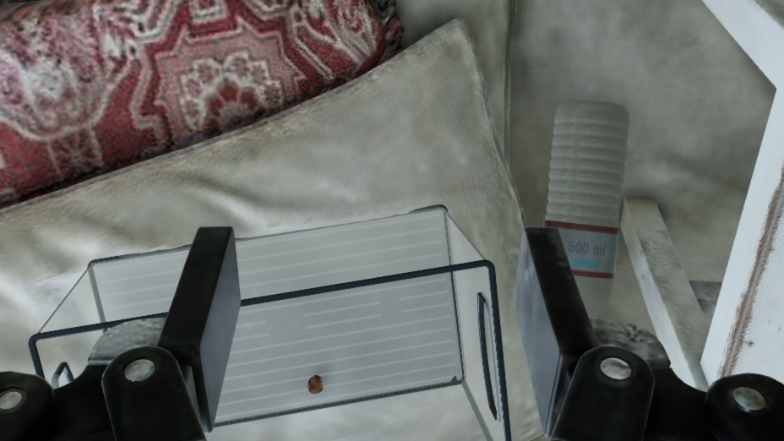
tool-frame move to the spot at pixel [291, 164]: left by 2 in, down by 7 in, forward by 13 in
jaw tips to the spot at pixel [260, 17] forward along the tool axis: 16 in
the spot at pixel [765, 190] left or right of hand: right
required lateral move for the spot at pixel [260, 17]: left
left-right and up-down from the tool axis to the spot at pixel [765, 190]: right by 8 in, down by 5 in
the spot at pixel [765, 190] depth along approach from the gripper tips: 9 in
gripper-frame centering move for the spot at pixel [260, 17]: left by 3 in, down by 4 in
